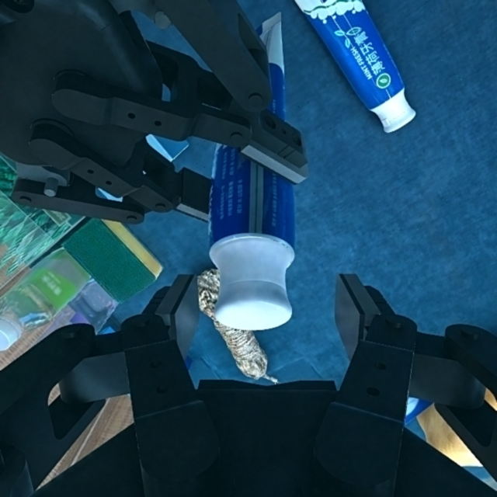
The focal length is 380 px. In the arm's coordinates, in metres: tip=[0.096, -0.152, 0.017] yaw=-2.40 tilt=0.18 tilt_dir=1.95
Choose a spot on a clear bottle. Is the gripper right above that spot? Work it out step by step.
Clear bottle: at (48, 293)
Going straight down, the gripper lands at: (266, 293)
Gap right in the picture ≈ -0.260 m
Gap up in the picture ≈ -0.149 m
Picture right, in the arm's axes = (cos(yaw), sin(yaw)) = (cos(-2.40), sin(-2.40)) = (-0.737, -0.675)
Picture up, in the arm's axes = (-sin(yaw), cos(yaw)) = (0.675, -0.737)
Move = gap right * picture right + gap up * picture up = -0.260 * (-0.737, -0.675) + (-0.149) * (0.675, -0.737) = (0.091, 0.285) m
Target = tip + move = (0.096, -0.152) + (0.091, 0.285) = (0.187, 0.133) m
Length of the move = sqrt(0.091^2 + 0.285^2) = 0.299 m
Lined up (within 0.02 m)? 0.299 >= 0.02, so no
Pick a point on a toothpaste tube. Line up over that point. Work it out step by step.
Toothpaste tube: at (354, 29)
Going straight down, the gripper lands at: (266, 293)
Gap right in the picture ≈ 0.062 m
Gap up in the picture ≈ 0.102 m
Picture right, in the arm's axes = (cos(yaw), sin(yaw)) = (cos(-2.40), sin(-2.40)) = (-0.737, -0.675)
Picture up, in the arm's axes = (-sin(yaw), cos(yaw)) = (0.675, -0.737)
Move = gap right * picture right + gap up * picture up = 0.062 * (-0.737, -0.675) + 0.102 * (0.675, -0.737) = (0.023, -0.117) m
Target = tip + move = (0.096, -0.152) + (0.023, -0.117) = (0.119, -0.269) m
Length of the move = sqrt(0.023^2 + (-0.117)^2) = 0.119 m
Lined up to begin with (within 0.02 m)? 0.119 >= 0.02, so no
